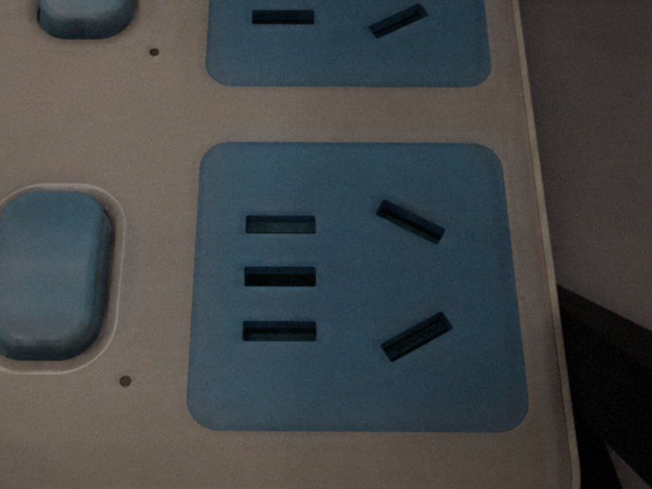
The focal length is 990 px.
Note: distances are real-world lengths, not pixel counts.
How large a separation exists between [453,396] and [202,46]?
5.2 cm

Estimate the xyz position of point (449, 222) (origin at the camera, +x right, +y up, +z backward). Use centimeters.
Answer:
(1.4, 0.2, -11.0)

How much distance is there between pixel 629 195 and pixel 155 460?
86mm

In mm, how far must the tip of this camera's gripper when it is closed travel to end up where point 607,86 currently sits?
74

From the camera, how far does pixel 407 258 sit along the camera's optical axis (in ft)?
0.353

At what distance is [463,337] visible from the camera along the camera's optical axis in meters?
0.103

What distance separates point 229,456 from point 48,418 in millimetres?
19

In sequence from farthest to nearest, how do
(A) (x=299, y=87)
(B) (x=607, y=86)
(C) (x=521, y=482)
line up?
(B) (x=607, y=86), (A) (x=299, y=87), (C) (x=521, y=482)

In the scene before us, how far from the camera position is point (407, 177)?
112mm

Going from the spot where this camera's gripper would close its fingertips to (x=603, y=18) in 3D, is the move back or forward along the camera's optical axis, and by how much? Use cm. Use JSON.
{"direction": "forward", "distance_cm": 4.0}

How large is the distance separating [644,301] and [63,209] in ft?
0.269

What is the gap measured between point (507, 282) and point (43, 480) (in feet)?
0.170

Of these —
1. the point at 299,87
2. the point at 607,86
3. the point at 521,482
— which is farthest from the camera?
the point at 607,86

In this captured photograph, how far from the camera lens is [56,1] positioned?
119 millimetres

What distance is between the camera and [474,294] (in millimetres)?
106

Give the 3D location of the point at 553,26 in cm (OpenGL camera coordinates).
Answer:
(3.7, 3.6, -16.3)

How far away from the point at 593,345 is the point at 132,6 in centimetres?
7.0

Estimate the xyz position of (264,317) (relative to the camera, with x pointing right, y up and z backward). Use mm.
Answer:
(-6, -8, -104)

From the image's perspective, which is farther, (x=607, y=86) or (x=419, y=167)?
(x=607, y=86)

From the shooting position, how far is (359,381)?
101 millimetres

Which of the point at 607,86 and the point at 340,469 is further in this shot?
the point at 607,86

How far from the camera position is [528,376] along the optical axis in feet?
0.333

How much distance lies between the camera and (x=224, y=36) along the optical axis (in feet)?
0.398

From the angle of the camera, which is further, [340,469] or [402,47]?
[402,47]

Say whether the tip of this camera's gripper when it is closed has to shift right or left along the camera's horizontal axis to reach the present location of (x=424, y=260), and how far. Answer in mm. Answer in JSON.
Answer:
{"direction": "right", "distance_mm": 21}

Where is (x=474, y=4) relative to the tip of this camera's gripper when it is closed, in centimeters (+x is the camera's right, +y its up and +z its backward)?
(2.9, 4.1, 0.0)

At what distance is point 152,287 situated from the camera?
105 millimetres
